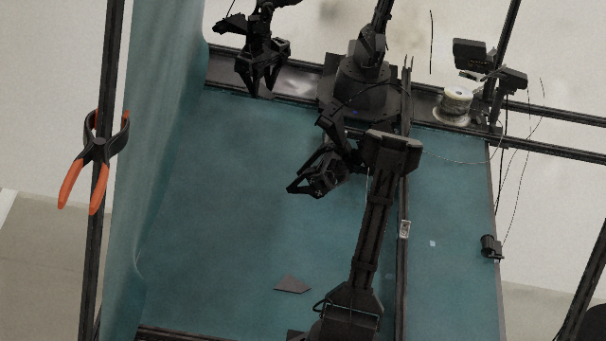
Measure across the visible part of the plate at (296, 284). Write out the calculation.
Actual span ≈ 6.1 cm
Edges: (279, 281), (310, 287)
Apparent span = √((310 - 279)² + (287 - 281)²) = 32 px
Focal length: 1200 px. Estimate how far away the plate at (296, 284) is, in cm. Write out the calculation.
Distance from the camera = focal length × actual span / apparent span = 1200 × 6.1 / 32 = 228.8 cm
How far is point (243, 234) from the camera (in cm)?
241.2
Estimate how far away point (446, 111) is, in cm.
288.4
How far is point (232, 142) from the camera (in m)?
2.670
